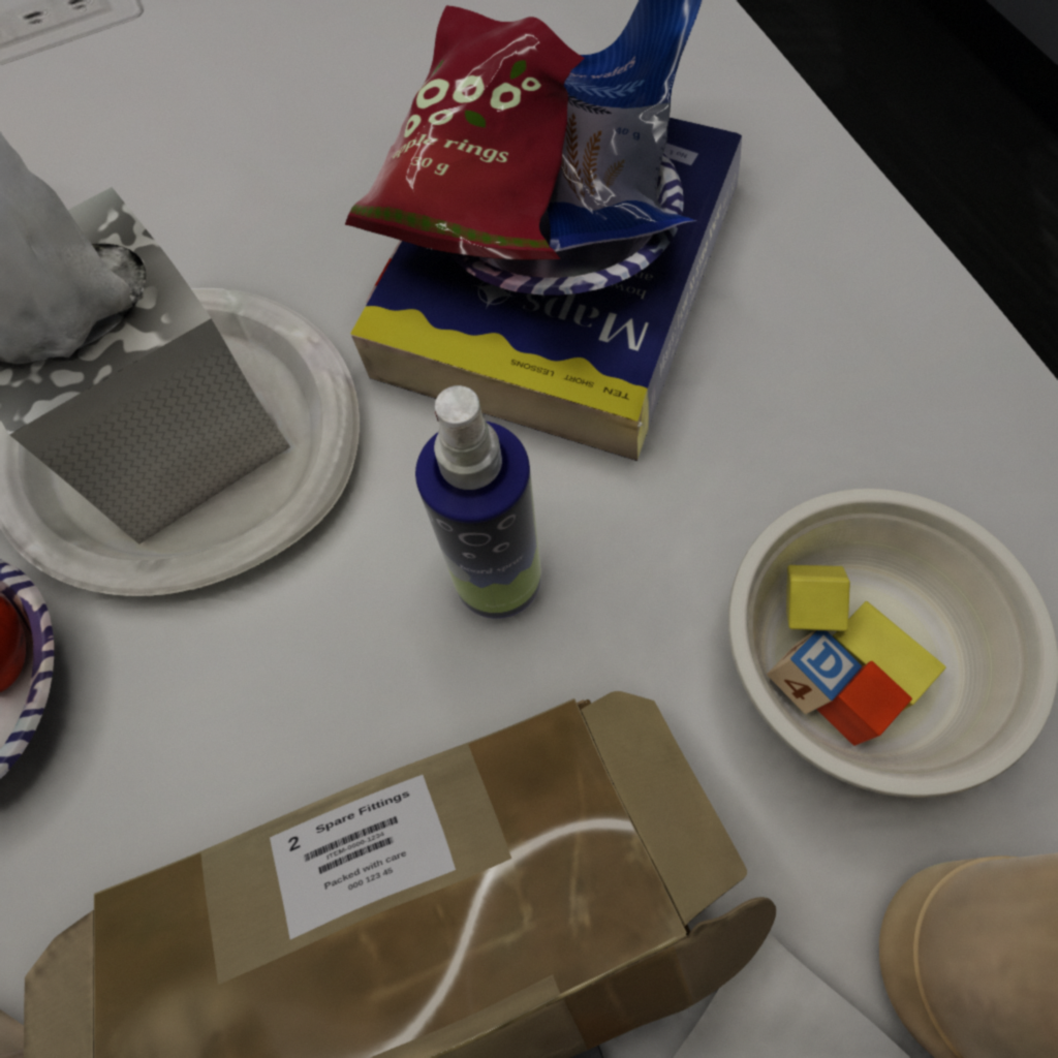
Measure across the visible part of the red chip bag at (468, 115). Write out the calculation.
True span: about 14.3 cm
Endpoints: (450, 252), (482, 15)
Span in pixels = sqrt((482 - 450)^2 + (252 - 15)^2) = 239 px
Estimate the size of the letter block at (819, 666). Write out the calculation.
True span: about 3.9 cm
Endpoints: (788, 697), (841, 645)
Span in pixels = sqrt((841 - 788)^2 + (697 - 645)^2) = 74 px
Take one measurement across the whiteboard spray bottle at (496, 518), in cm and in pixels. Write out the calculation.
True span: about 4.8 cm
Endpoints: (435, 533), (534, 510)
Span in pixels = sqrt((534 - 435)^2 + (533 - 510)^2) = 102 px
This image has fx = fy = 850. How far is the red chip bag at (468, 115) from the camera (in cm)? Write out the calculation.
Depth = focal length * true span / span in pixels = 850 * 14.3 / 239 = 50.9 cm
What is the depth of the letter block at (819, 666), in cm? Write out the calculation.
Depth = focal length * true span / span in pixels = 850 * 3.9 / 74 = 44.8 cm
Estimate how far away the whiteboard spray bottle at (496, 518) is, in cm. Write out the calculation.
Depth = focal length * true span / span in pixels = 850 * 4.8 / 102 = 40.0 cm
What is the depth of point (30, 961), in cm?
42.9
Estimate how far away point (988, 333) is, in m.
0.557
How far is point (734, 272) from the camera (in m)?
0.587
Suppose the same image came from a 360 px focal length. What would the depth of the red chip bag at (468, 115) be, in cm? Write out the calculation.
Depth = focal length * true span / span in pixels = 360 * 14.3 / 239 = 21.5 cm
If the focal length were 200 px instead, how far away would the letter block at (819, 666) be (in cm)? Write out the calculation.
Depth = focal length * true span / span in pixels = 200 * 3.9 / 74 = 10.5 cm
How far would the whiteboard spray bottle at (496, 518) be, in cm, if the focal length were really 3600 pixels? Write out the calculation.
Depth = focal length * true span / span in pixels = 3600 * 4.8 / 102 = 169.4 cm
